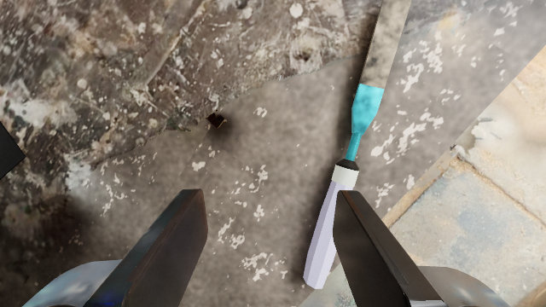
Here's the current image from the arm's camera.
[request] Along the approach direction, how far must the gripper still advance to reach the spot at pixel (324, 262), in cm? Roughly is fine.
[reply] 6 centimetres
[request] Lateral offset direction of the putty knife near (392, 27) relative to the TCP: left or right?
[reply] right
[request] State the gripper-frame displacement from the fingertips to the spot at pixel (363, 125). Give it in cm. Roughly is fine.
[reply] right 8 centimetres, up 1 centimetre and forward 10 centimetres
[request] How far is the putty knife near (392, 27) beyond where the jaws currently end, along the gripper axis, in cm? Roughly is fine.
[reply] 12 centimetres
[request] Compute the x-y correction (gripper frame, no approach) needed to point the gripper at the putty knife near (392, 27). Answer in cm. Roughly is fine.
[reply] right 10 centimetres and up 8 centimetres
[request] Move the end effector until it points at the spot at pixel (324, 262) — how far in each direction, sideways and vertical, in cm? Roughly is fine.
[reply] right 5 centimetres and down 10 centimetres
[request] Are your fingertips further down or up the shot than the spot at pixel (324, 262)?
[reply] up
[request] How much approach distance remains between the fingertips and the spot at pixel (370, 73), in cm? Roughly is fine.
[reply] 11 centimetres
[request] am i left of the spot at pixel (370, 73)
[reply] yep
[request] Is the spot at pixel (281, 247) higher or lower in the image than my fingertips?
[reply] lower
